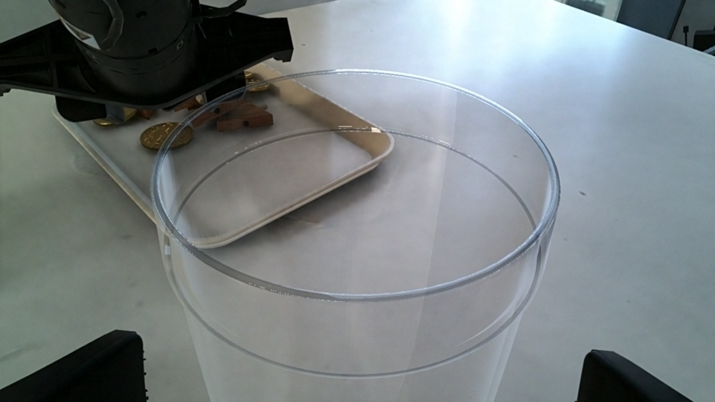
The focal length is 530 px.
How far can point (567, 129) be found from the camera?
43.5 cm

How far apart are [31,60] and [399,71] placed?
325mm

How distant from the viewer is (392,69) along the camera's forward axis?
522 millimetres

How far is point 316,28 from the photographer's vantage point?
60.6 centimetres

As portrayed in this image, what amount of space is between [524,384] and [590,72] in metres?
0.380

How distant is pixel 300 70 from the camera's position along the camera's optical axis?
1.692 feet

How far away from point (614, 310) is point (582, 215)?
80 mm

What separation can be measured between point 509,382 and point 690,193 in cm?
21.9

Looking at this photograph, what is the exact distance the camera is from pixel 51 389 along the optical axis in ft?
0.294

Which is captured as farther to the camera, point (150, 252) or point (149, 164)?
point (149, 164)

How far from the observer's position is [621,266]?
0.311 meters

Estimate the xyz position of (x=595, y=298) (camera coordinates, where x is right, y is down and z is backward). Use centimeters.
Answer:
(13.0, 5.3, -29.1)

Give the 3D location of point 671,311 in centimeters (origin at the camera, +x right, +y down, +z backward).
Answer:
(16.8, 5.9, -28.4)

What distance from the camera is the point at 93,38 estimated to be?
22.1 centimetres

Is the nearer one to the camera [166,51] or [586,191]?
[166,51]

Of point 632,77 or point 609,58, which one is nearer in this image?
point 632,77

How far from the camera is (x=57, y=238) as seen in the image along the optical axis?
32.2 cm

